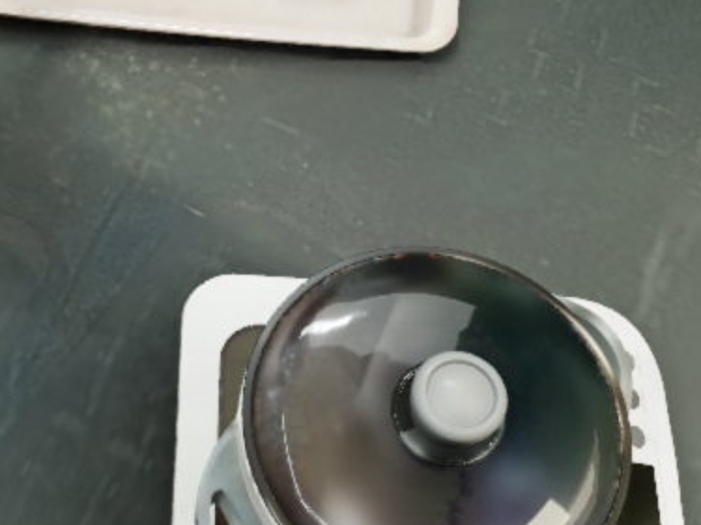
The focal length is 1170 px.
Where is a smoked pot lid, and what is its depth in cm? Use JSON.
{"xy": [417, 374], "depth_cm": 32.1}
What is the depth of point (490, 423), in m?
0.317
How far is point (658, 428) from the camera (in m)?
0.429
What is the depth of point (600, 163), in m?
0.504
